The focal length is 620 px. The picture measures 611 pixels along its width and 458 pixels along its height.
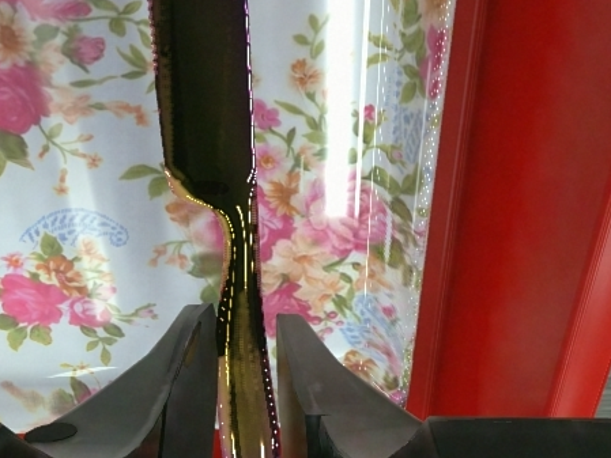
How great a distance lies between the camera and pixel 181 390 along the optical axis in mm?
101

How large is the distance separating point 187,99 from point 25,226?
4.70 inches

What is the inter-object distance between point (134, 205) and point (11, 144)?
0.142 feet

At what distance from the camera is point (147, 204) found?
210 millimetres

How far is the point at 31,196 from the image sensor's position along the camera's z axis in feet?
0.674

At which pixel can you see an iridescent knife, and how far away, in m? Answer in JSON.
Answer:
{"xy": [183, 44], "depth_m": 0.116}

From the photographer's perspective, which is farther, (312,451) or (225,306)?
(225,306)

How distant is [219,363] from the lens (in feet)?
0.492

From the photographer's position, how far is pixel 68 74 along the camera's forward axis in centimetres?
18.6

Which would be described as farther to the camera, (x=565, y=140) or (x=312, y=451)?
(x=565, y=140)

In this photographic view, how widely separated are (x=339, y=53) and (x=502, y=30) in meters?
0.046

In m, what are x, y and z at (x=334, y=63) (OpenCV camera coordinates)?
(0.008, -0.050, 0.189)

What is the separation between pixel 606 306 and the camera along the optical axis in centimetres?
15.0

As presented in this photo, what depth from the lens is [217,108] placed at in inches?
4.80

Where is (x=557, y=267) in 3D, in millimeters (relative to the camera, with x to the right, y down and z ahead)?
(62, 9, 158)

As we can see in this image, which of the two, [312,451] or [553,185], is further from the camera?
[553,185]

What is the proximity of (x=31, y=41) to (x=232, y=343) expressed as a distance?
4.30 inches

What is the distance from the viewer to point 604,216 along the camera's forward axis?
138 millimetres
